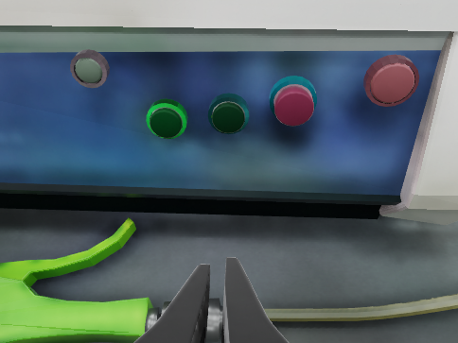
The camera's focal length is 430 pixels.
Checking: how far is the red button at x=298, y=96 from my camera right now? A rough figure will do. approx. 18 cm
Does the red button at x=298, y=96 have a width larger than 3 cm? no
